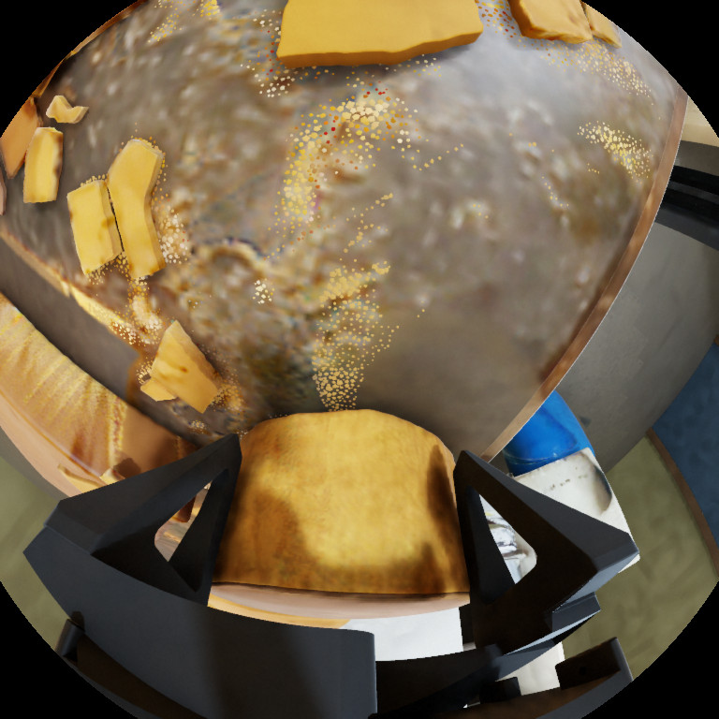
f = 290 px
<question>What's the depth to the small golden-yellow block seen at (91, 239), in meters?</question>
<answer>0.074 meters</answer>
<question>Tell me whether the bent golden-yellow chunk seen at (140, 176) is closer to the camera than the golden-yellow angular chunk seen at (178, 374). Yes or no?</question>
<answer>yes</answer>
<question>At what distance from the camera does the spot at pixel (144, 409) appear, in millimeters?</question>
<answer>136 millimeters</answer>
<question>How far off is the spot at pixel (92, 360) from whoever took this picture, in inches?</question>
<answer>4.6 inches</answer>
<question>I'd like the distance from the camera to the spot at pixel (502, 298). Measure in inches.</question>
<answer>3.9 inches</answer>
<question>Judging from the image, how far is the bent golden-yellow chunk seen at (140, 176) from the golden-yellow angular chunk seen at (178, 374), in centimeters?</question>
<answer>8.1 centimeters</answer>
